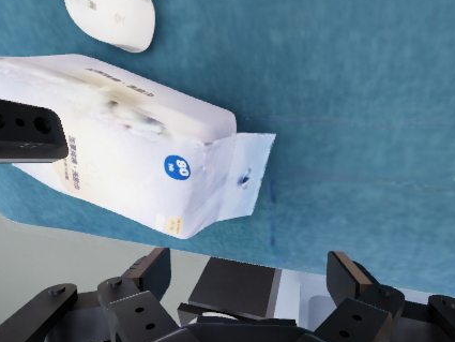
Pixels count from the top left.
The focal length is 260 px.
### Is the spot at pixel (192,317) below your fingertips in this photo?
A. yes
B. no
A

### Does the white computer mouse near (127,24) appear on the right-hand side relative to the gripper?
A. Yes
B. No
B

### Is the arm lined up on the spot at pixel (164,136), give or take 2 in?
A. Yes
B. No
B

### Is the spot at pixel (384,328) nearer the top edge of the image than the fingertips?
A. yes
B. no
B

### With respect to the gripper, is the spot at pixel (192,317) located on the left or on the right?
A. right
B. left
B

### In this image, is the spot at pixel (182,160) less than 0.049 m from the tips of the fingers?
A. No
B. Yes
A

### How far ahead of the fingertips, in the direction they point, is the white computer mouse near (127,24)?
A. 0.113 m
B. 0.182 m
A

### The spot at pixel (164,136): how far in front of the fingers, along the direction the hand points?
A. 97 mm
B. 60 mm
B

